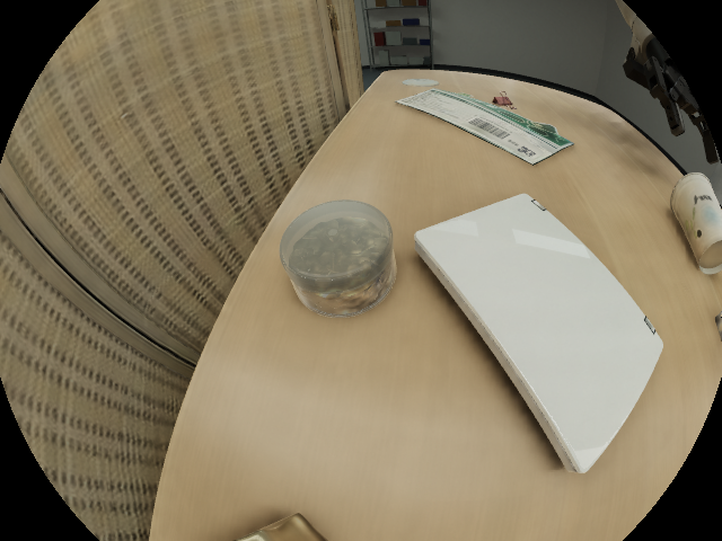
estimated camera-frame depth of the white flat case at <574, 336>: 9 cm
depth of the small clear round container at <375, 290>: 12 cm
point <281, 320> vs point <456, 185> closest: Point <281, 320>
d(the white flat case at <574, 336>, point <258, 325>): 16 cm
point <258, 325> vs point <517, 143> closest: Point <258, 325>
